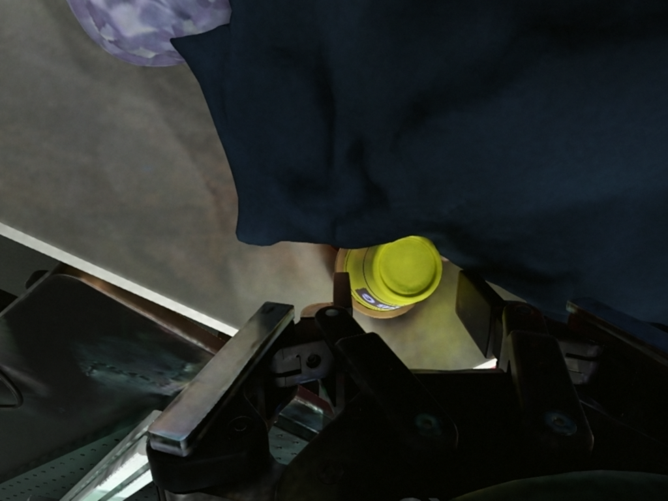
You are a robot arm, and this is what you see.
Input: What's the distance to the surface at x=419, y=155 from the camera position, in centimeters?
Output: 10.2 cm from the camera.
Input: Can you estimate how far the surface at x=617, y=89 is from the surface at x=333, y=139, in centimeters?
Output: Best guess: 7.3 cm.
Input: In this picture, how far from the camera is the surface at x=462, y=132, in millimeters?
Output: Somewhere near 93 mm.
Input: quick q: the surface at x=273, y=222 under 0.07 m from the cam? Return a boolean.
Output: false
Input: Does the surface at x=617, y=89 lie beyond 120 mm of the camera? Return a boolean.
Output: false
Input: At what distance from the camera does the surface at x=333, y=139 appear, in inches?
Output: Its depth is about 4.6 in.
